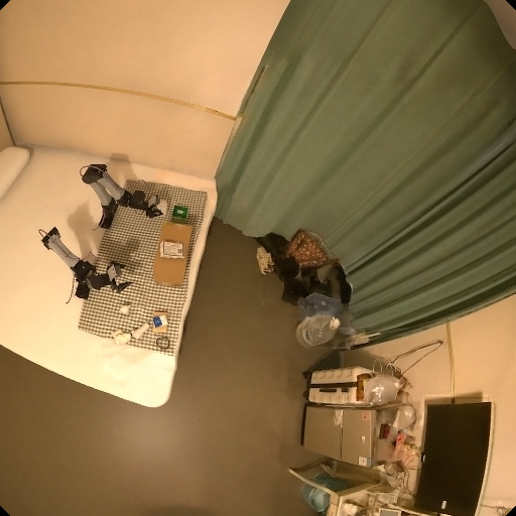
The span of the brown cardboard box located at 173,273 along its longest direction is 339mm.
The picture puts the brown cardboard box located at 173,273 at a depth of 1190mm.
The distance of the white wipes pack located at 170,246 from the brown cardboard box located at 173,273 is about 139mm.
